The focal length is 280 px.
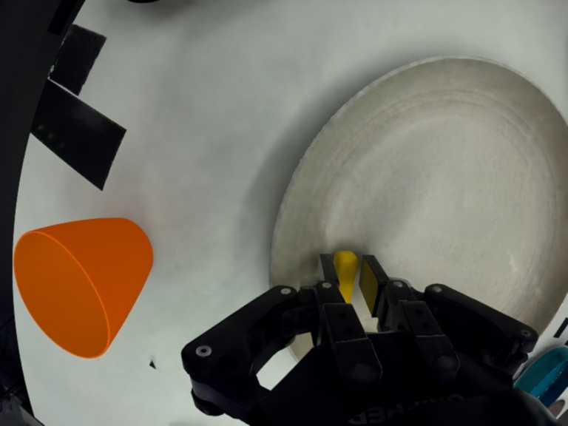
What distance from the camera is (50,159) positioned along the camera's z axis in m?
0.173

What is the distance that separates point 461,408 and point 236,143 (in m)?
0.164

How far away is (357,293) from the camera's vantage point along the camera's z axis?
180 millimetres

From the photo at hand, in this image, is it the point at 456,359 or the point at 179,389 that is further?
the point at 179,389

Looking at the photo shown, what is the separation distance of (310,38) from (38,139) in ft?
0.758

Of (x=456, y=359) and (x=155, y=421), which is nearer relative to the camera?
(x=456, y=359)

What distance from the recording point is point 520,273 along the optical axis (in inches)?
6.77

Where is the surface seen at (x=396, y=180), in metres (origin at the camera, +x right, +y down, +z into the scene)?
(0.068, -0.020, 0.161)

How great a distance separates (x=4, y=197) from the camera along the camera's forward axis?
102.0 cm

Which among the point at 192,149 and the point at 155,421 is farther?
the point at 155,421

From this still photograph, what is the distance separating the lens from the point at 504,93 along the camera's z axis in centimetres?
13.0

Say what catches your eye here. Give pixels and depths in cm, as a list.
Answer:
- orange cup (85,296): 15.7 cm

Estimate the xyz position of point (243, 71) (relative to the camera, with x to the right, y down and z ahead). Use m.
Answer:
(-0.024, -0.086, 0.154)

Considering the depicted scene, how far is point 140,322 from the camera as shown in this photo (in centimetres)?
20.3

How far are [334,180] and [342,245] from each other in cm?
4.1

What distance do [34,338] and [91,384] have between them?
0.319 feet

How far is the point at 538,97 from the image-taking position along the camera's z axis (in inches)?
4.54

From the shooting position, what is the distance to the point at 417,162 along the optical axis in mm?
157
